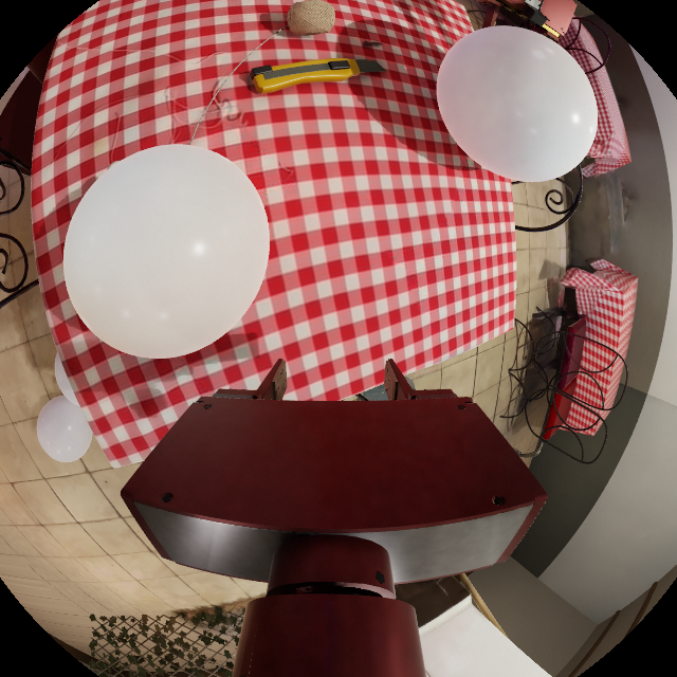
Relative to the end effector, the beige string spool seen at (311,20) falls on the left.
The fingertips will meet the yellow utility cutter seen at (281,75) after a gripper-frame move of 5.6 centimeters to the left, 28.8 centimeters up and 7.0 centimeters forward.
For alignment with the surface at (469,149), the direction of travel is right.
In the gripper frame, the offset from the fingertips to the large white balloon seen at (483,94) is 14.4 centimeters to the right, 26.4 centimeters up and 4.2 centimeters forward.
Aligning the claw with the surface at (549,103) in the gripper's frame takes 19.9 centimeters to the right and 25.6 centimeters up.
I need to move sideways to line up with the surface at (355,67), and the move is 2.3 centimeters to the right.
